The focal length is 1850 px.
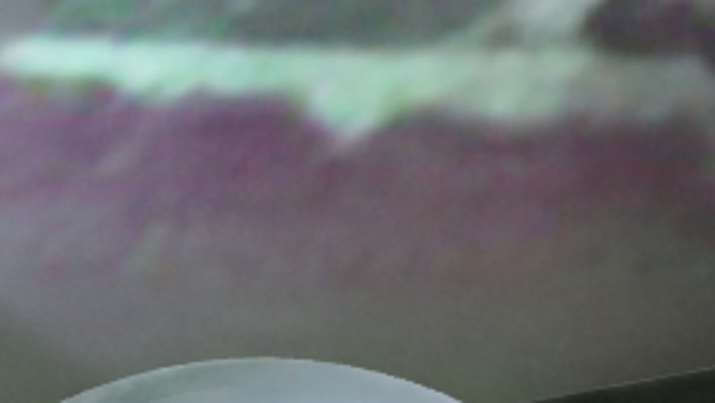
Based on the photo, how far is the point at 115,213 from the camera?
0.203 m

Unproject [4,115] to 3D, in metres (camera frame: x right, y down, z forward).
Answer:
(-0.041, -0.010, 0.212)

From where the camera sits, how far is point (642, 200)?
0.201 meters

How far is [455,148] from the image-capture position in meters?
0.207

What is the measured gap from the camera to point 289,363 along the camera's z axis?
109 mm

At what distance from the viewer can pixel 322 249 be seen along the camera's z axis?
0.654 feet

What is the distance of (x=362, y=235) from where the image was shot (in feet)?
0.656

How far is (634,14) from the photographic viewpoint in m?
0.219

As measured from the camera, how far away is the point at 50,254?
7.86 inches

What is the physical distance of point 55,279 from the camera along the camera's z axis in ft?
0.649

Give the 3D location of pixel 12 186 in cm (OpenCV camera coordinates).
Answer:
(-3.9, -0.2, 20.6)
